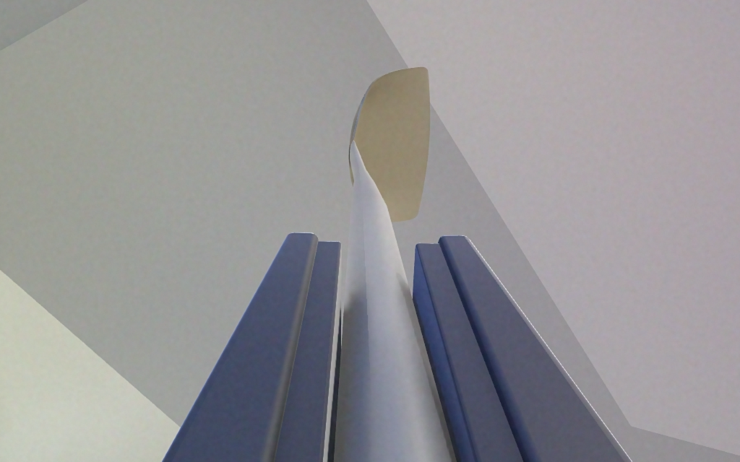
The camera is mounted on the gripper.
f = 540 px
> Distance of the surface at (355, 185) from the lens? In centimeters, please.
15.9 cm.
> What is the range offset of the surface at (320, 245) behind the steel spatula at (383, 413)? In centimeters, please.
3.0 cm.
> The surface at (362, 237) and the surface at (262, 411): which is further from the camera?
The surface at (362, 237).
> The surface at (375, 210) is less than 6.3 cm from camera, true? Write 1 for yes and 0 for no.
0
